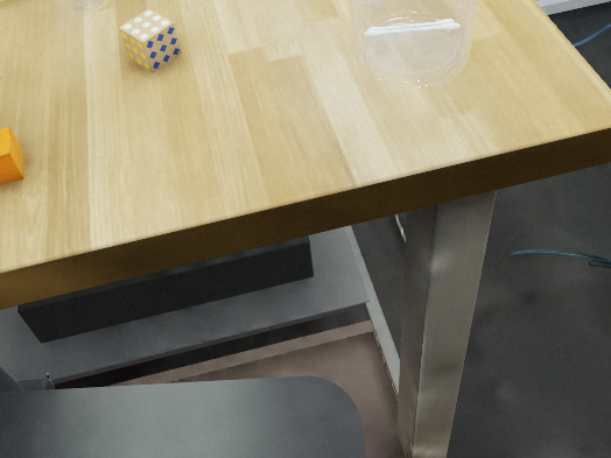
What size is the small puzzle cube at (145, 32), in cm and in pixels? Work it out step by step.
Actual size: about 4.1 cm
Endpoints: (135, 16), (166, 63)
Apparent size = sqrt((166 - 135)^2 + (63 - 16)^2) = 56 px
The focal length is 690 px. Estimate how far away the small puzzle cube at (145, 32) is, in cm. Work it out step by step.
Distance from the camera = focal length * actual size / apparent size = 690 * 4.1 / 56 = 50.5 cm
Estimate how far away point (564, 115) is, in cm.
43.5
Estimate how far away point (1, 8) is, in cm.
59.7
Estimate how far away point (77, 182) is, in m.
0.443
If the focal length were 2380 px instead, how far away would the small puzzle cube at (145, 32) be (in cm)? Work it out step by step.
Distance from the camera = focal length * actual size / apparent size = 2380 * 4.1 / 56 = 174.2 cm
